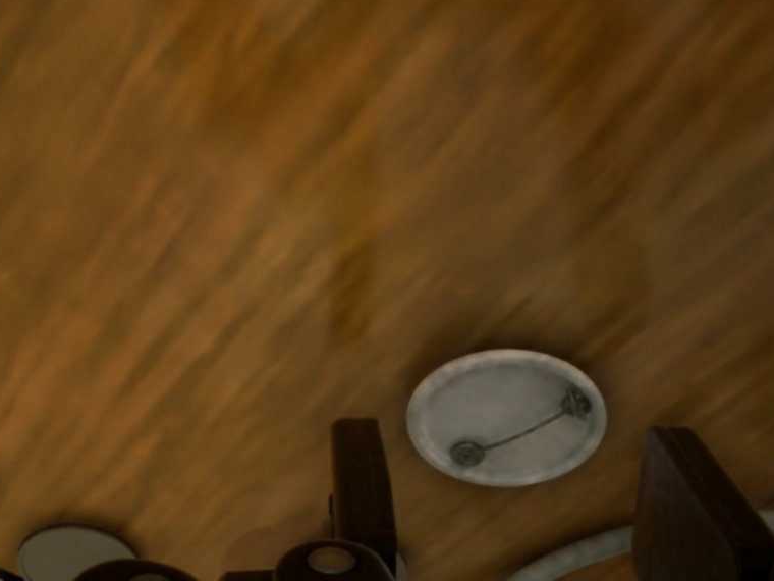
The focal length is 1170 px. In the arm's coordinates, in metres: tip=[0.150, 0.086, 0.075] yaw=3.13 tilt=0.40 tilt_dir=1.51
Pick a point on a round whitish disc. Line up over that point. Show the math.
Round whitish disc: at (558, 414)
Where the gripper would land: (492, 429)
Offset right in the image ≈ 0.008 m
Offset up in the image ≈ 0.005 m
Image right, in the arm's axes = (cos(yaw), sin(yaw)) = (cos(3.13), sin(3.13)) = (-1.000, 0.012)
Image up, in the arm's axes = (-sin(yaw), cos(yaw)) = (-0.012, -1.000)
Move = offset right · image right + offset up · image up = 0.008 · (-1.000, 0.012) + 0.005 · (-0.012, -1.000) = (-0.008, -0.005) m
Target = tip + move = (0.150, 0.086) + (-0.008, -0.005) = (0.142, 0.081) m
Length of the move = √((-0.008)² + (-0.005)²) = 0.009 m
Lined up already (within 0.02 m)? 0.009 < 0.02, so yes
